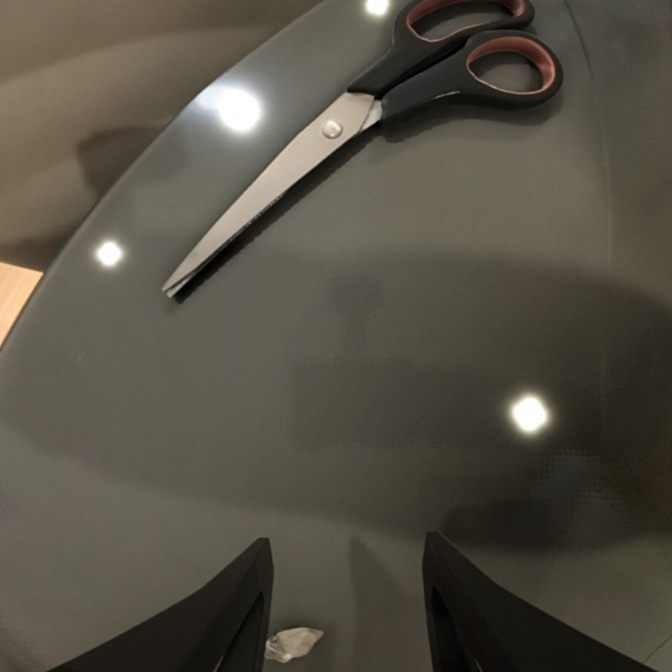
<question>Measure how far the point at x=18, y=268 and the point at x=580, y=97 are from each other. Measure in inches. A rough figure will do.</question>
<answer>54</answer>
<question>Which sits further from the lens, the point at x=256, y=519 or the point at x=18, y=268?</question>
<answer>point at x=18, y=268</answer>
<question>I want to know how far the point at x=580, y=97 is from the camera. Measure in inches. A rough figure will do.</question>
<answer>6</answer>
<question>From the point at x=300, y=395, how far is the point at x=530, y=199, in inches? A rough figure will do.</question>
<answer>5</answer>
